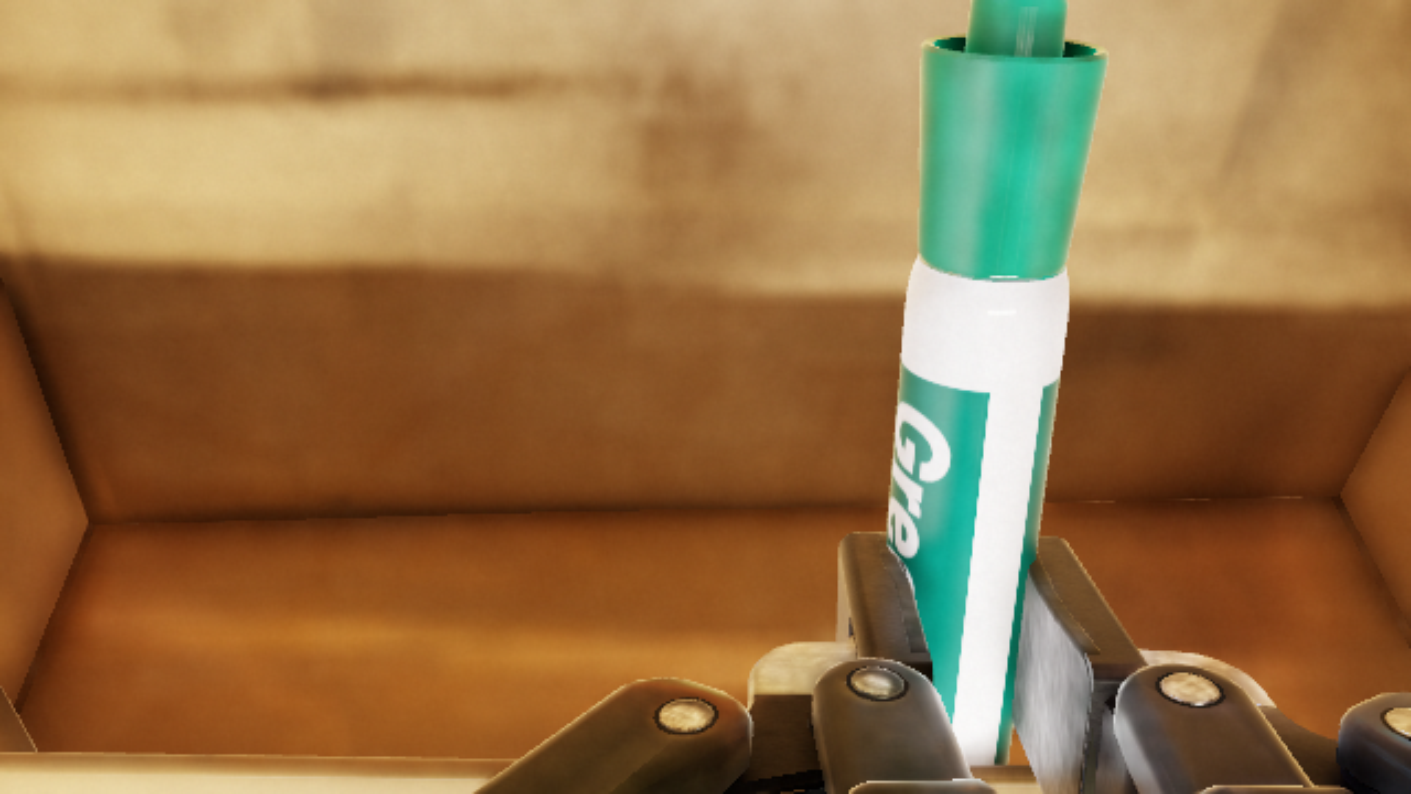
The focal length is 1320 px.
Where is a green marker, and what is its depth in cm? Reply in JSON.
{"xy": [999, 431], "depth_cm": 14.4}
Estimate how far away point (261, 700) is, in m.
0.321
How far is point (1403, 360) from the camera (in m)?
0.343
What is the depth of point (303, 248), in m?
0.302
